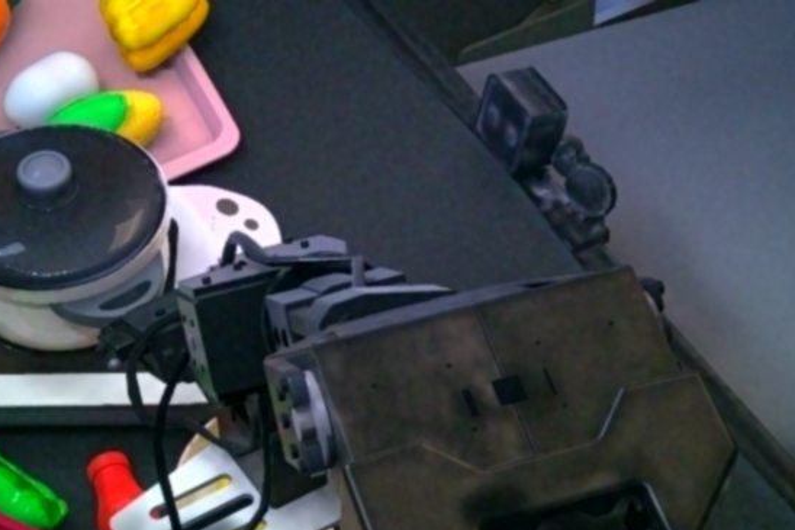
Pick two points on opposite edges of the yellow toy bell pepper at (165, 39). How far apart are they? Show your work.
Real size ≈ 5.4 cm
Endpoints: (126, 62), (205, 17)
Size in pixels = √((205 − 126)² + (62 − 17)²) = 91 px
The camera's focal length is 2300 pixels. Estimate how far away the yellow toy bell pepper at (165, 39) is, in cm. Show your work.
Distance from the camera = focal length × real size ÷ size in pixels = 2300 × 5.4 ÷ 91 = 136.5 cm
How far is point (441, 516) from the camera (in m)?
0.55
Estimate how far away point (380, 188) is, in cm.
129.7
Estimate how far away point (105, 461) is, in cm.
113.7
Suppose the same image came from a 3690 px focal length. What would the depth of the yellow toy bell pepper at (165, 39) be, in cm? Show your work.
Distance from the camera = focal length × real size ÷ size in pixels = 3690 × 5.4 ÷ 91 = 219.0 cm
